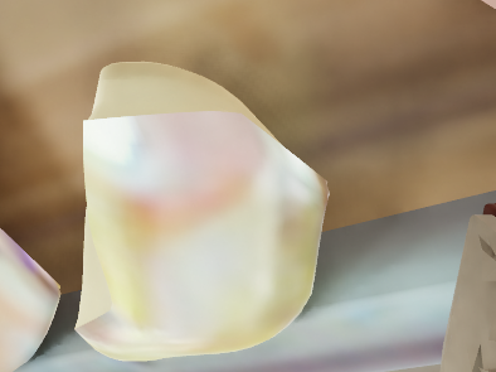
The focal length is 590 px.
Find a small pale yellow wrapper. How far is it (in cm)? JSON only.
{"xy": [171, 145], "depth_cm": 8.5}
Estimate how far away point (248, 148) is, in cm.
9.1
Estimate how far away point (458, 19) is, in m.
0.113
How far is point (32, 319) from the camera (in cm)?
14.9
